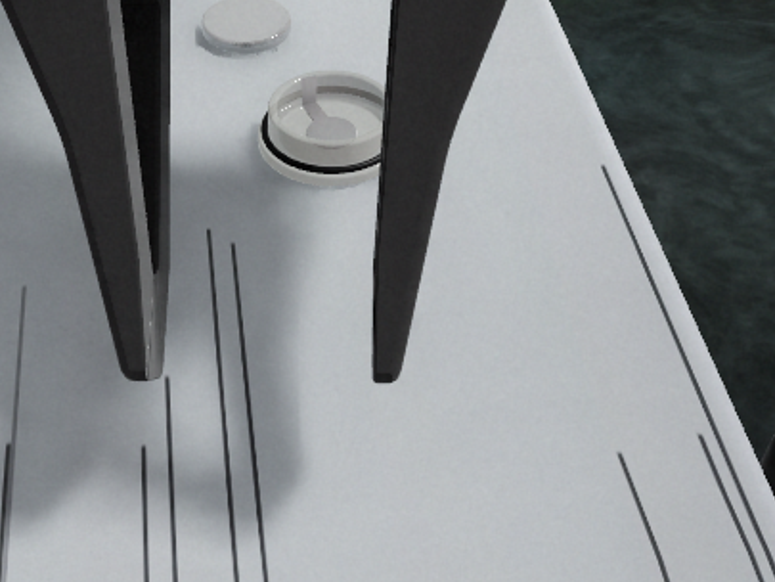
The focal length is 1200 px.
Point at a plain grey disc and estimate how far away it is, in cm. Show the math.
Location: (263, 18)
Edge pixels: (201, 24), (290, 24)
Size in pixels = 290 - 201 = 89 px
True size ~ 2.0 cm
Distance = focal length * true size / size in pixels = 1200 * 2.0 / 89 = 27.0 cm
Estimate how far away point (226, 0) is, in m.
0.271
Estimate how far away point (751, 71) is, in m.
1.046
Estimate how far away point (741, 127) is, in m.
0.994
